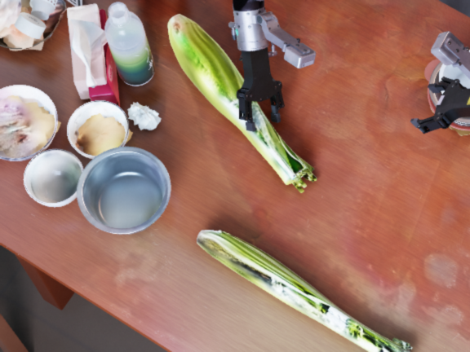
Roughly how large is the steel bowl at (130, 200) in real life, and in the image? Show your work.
Real size ~ 17.0 cm
Edges: (76, 190), (171, 190)
Apparent size = 171 - 76 = 95 px
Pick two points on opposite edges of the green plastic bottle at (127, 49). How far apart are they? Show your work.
Real size ~ 6.9 cm
Edges: (112, 55), (148, 43)
Apparent size = sqrt((148 - 112)**2 + (55 - 43)**2) = 38 px
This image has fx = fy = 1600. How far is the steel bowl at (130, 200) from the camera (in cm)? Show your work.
Distance from the camera = focal length * real size / apparent size = 1600 * 17.0 / 95 = 286.3 cm
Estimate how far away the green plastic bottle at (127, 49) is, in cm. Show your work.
Distance from the camera = focal length * real size / apparent size = 1600 * 6.9 / 38 = 290.5 cm
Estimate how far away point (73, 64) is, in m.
2.96
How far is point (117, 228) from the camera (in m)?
2.85
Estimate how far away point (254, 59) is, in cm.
289.4
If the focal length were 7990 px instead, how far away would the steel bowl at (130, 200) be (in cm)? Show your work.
Distance from the camera = focal length * real size / apparent size = 7990 * 17.0 / 95 = 1429.8 cm
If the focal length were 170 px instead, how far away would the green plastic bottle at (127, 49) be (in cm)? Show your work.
Distance from the camera = focal length * real size / apparent size = 170 * 6.9 / 38 = 30.9 cm
